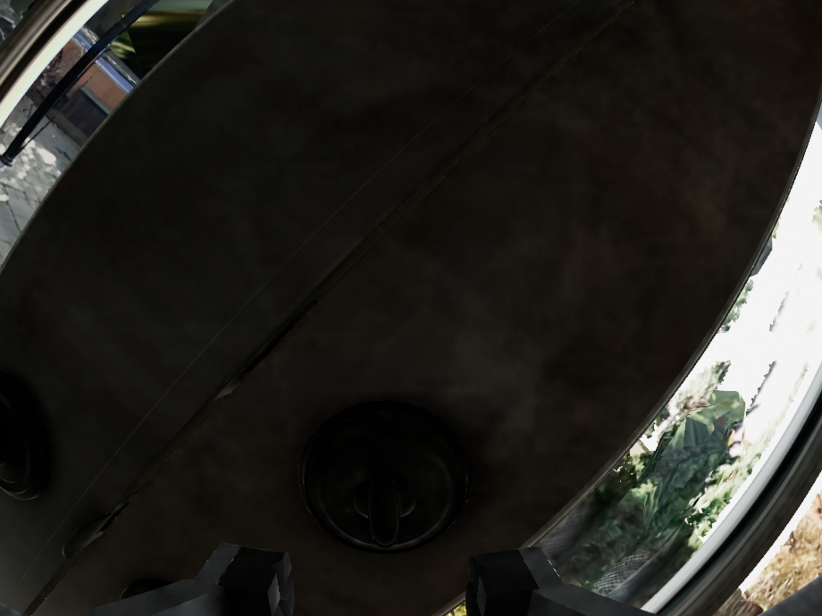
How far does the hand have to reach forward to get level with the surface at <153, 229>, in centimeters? 6.8cm.
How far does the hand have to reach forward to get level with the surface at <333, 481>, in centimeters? 5.3cm.
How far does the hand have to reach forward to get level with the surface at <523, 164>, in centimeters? 6.6cm.
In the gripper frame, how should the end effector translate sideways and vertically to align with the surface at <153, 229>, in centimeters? Left by 9.2cm; up by 8.9cm.
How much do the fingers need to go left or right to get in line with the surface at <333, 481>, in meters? Left by 0.016m.
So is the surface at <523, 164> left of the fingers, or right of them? Right.
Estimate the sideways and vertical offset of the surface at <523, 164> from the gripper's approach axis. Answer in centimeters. Right by 5.2cm; up by 11.2cm.
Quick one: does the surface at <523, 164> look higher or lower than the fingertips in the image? Higher.
